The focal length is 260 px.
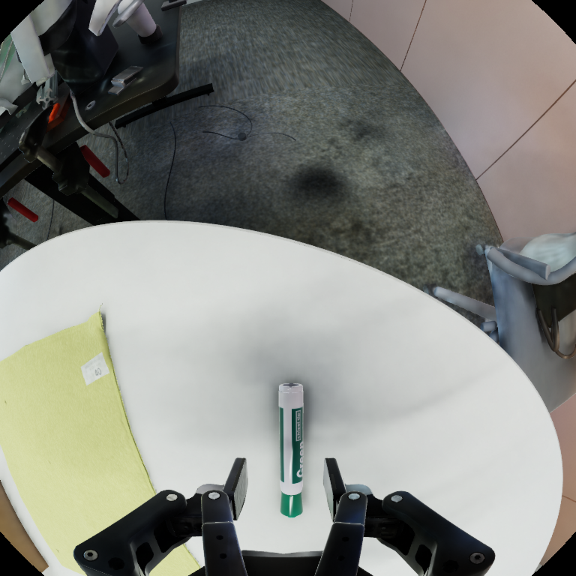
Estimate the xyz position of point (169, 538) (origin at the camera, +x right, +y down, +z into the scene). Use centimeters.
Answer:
(-5.2, 11.1, 6.8)

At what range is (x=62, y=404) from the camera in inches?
7.04

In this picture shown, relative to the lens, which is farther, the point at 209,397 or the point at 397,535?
the point at 209,397

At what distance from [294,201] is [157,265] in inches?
34.25

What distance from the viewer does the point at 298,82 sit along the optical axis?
3.788 feet

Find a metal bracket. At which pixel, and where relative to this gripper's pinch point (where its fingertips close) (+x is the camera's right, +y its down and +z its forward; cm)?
[116, 90], offset (-21.2, -35.4, 7.8)

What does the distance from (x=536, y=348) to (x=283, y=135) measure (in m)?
1.248

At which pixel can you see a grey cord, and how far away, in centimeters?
(115,142), 26.3 centimeters

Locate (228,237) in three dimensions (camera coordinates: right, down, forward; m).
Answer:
(-0.050, -0.043, 0.212)

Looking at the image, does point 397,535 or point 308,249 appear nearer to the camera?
point 397,535

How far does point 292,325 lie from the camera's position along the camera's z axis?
198mm

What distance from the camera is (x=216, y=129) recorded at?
1.086 metres

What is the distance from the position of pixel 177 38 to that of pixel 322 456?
55.5cm

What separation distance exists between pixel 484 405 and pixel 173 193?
1211mm

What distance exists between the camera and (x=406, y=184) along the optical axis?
3.344 feet

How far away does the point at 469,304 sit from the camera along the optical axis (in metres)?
0.805

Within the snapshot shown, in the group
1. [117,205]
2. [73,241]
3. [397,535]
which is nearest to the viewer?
[397,535]

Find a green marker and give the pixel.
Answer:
(289, 469)

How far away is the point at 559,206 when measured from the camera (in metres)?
0.582

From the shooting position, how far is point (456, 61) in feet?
2.469
